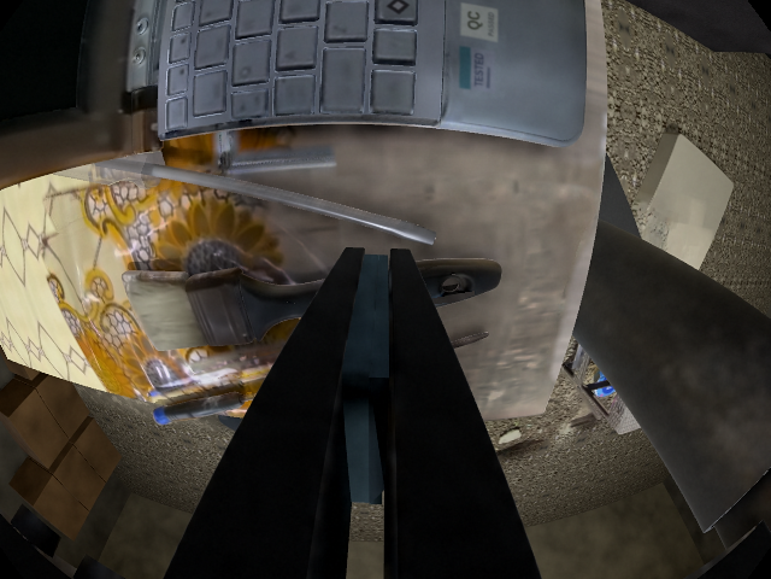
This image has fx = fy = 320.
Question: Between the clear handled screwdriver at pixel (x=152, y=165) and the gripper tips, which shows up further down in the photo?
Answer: In the photo, the gripper tips appear further down.

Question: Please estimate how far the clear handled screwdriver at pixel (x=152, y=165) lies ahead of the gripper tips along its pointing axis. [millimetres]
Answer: It's 60 millimetres.

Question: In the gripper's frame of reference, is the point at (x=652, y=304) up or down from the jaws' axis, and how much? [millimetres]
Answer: The gripper's vertical error to the point at (x=652, y=304), expressed in its own frame, is 63 millimetres down.

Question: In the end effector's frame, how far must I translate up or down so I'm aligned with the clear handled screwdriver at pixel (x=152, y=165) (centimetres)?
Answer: For the arm to point straight at the clear handled screwdriver at pixel (x=152, y=165), its up/down shift in the tool frame is 4.0 centimetres up.

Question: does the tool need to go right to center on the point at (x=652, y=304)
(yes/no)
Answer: yes

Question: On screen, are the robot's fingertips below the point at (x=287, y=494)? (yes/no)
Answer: No.

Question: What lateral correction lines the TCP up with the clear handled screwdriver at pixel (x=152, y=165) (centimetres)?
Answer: For the clear handled screwdriver at pixel (x=152, y=165): 10.4 centimetres left.

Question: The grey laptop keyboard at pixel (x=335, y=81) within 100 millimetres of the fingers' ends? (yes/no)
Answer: yes

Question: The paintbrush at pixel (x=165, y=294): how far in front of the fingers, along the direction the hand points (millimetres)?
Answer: 64 millimetres forward.

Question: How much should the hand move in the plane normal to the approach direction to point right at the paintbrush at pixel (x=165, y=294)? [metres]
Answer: The in-plane displacement from the gripper axis to the paintbrush at pixel (x=165, y=294) amounts to 0.115 metres left and 0.027 metres down.

